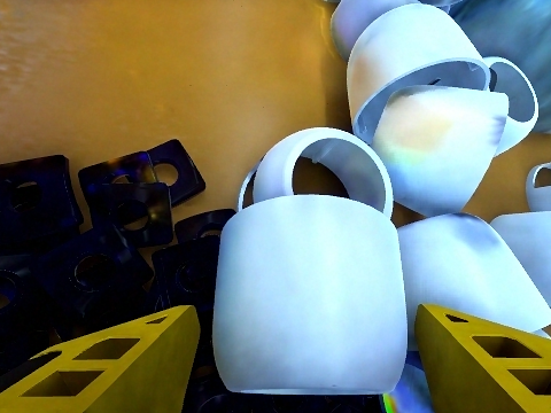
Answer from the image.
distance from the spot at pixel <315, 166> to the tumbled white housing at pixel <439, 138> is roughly six centimetres
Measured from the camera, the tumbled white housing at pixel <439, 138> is ten centimetres away.
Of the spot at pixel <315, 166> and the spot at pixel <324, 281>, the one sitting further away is the spot at pixel <315, 166>.
